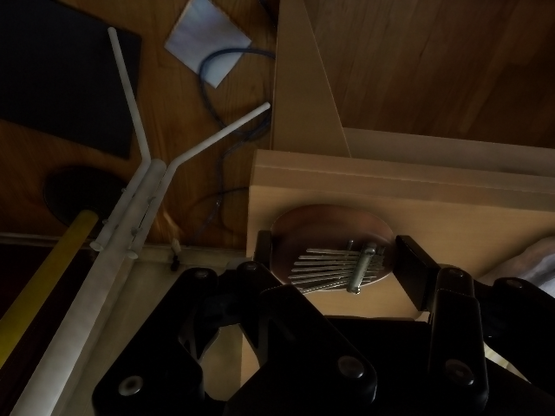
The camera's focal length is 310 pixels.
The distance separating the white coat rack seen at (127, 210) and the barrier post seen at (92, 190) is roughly 61 centimetres.
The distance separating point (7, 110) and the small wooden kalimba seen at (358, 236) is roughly 118 centimetres.
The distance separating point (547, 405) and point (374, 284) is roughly 14 centimetres.
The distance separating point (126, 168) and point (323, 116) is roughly 98 centimetres.
